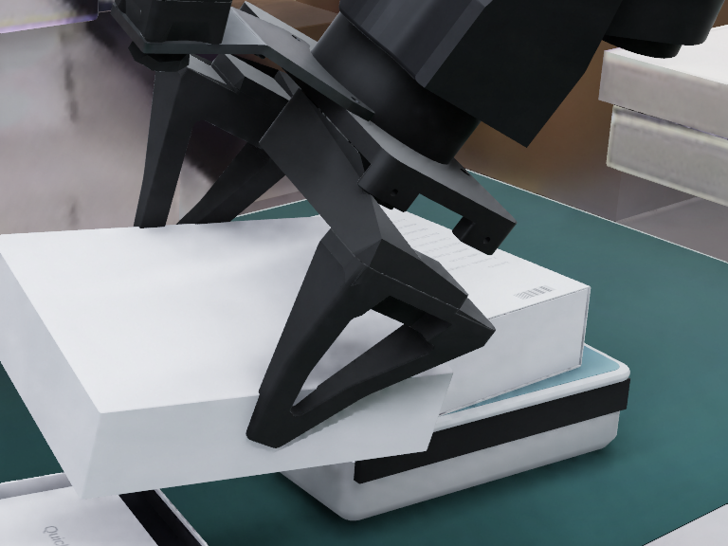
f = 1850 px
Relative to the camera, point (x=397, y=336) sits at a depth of 578 millimeters.
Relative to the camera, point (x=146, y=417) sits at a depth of 550 millimeters.
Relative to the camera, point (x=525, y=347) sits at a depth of 744 millimeters.
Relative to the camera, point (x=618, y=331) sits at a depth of 920 millimeters.
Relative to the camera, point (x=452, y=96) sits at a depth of 551 millimeters.
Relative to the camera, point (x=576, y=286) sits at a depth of 760 millimeters.
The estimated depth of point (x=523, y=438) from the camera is 754 millimeters.
